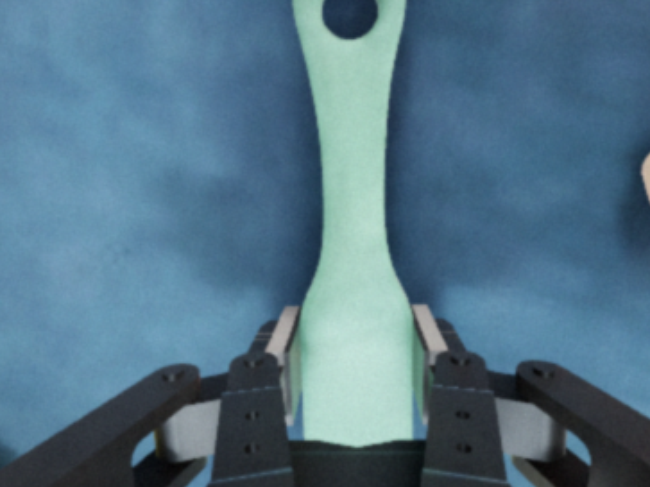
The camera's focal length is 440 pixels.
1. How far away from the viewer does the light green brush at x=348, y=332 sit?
13.6 centimeters
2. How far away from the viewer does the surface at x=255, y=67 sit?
14.7 centimeters
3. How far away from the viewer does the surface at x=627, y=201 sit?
14.9 centimeters
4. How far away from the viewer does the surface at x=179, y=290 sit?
16.7 centimeters
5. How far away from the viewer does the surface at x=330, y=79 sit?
12.0 centimeters
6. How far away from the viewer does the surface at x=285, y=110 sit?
14.9 centimeters
